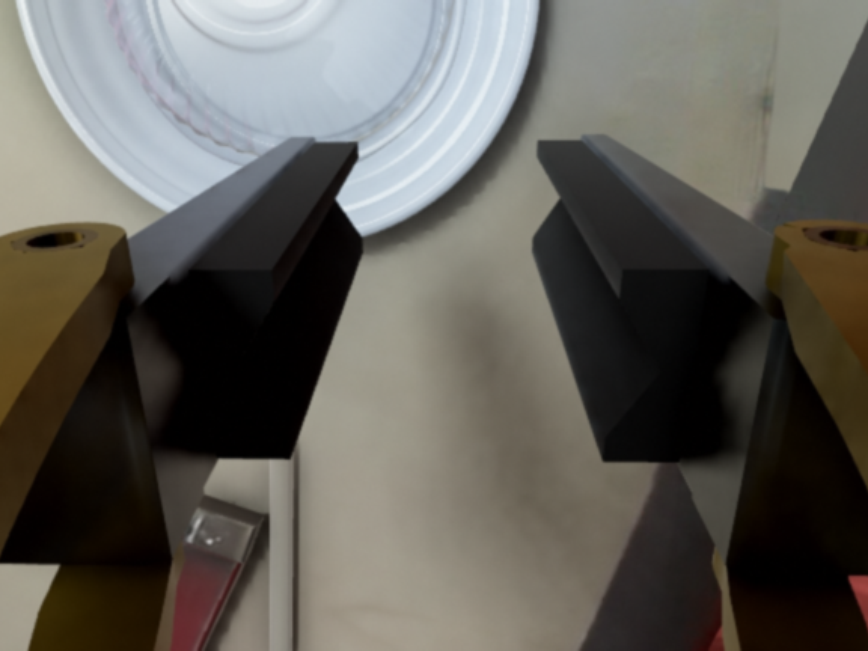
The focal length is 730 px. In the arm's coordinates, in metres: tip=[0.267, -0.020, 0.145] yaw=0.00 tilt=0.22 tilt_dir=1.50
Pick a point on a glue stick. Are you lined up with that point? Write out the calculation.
Glue stick: pixel (282, 556)
Spot straight below the gripper: (443, 193)
Error right in the picture ~ -0.049 m
Error up in the picture ~ -0.107 m
Picture right, in the arm's axes = (cos(yaw), sin(yaw)) = (cos(0.00), sin(0.00)) = (1.000, 0.000)
Picture up, in the arm's axes = (-sin(yaw), cos(yaw)) = (0.000, 1.000)
Move = error right * picture right + error up * picture up = -0.049 * (1.000, 0.000) + (-0.107) * (0.000, 1.000) = (-0.049, -0.107) m
New position = tip + move = (0.267, -0.020) + (-0.049, -0.107) = (0.218, -0.127) m
Length of the move = sqrt((-0.049)**2 + (-0.107)**2) = 0.118 m
Lined up (within 0.02 m)? 0.118 >= 0.02, so no
